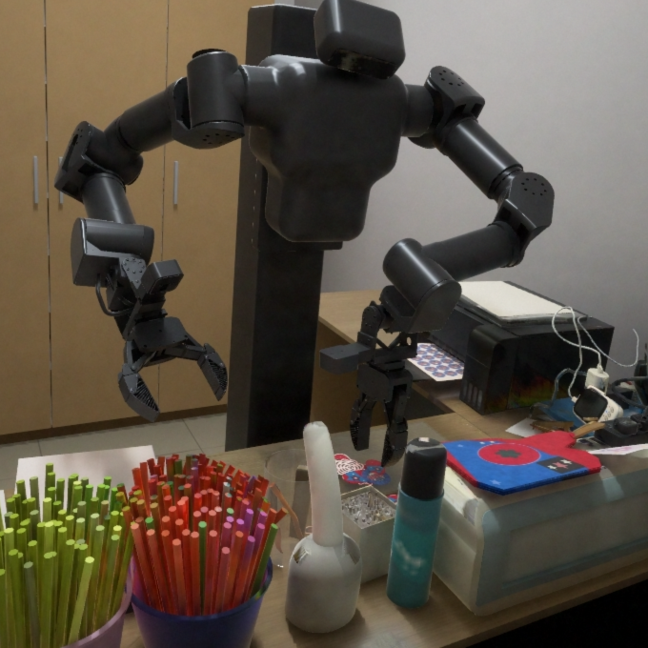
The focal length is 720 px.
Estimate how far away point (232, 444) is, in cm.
168.8
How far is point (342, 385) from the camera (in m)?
2.41
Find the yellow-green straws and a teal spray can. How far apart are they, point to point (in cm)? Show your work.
Yellow-green straws: pixel (13, 581), depth: about 65.7 cm
Teal spray can: pixel (419, 566), depth: about 92.3 cm
Gap across the image: about 40.1 cm
Depth gap = 92.3 - 65.7 = 26.6 cm
Total distance = sqrt(gap across the image^2 + depth gap^2) = sqrt(40.1^2 + 26.6^2) = 48.1 cm
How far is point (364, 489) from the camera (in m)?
1.05
